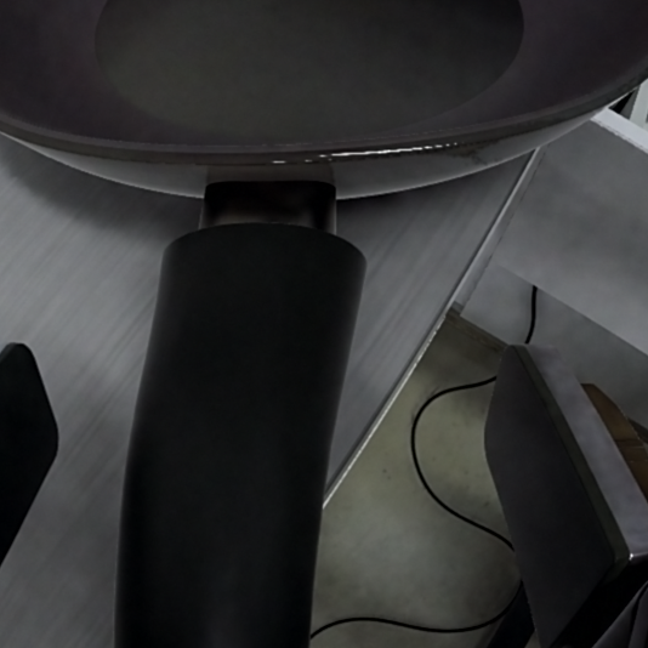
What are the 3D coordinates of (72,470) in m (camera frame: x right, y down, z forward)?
(-0.073, 0.043, 0.133)

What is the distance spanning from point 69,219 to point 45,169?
0.03m

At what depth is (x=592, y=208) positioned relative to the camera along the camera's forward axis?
0.29 meters

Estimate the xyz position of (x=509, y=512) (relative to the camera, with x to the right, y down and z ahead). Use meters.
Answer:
(0.025, 0.026, 0.065)

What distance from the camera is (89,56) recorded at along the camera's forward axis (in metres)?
0.19

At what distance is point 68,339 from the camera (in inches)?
5.84

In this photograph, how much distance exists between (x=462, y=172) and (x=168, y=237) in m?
0.09

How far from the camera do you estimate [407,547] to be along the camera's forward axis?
957 millimetres

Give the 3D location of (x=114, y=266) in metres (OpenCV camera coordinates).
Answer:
(-0.068, -0.018, 0.157)

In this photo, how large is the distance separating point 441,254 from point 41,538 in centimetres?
14.9

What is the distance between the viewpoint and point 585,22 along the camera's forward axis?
180 millimetres

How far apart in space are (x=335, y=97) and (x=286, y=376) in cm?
13.6

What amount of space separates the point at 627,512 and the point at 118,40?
243 millimetres

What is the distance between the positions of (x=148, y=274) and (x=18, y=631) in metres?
0.12

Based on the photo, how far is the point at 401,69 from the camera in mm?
180

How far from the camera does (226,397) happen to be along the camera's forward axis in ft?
0.22

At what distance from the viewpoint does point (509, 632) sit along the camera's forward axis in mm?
824

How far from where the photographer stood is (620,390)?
86.9 centimetres
